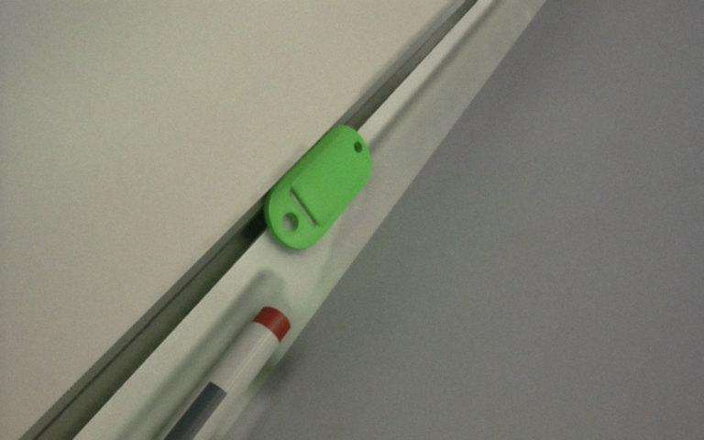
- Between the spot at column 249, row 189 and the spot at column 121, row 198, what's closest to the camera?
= spot at column 121, row 198
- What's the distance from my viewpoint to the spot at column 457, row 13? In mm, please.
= 246
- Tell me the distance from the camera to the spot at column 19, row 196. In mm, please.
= 88
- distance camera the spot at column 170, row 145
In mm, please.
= 109
